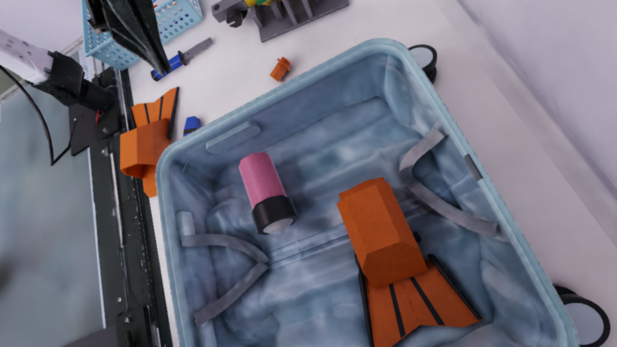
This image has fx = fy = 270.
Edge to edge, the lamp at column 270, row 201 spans 0.058 m.
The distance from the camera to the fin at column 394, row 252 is 0.343 m.
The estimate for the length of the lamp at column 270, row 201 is 0.136 m.
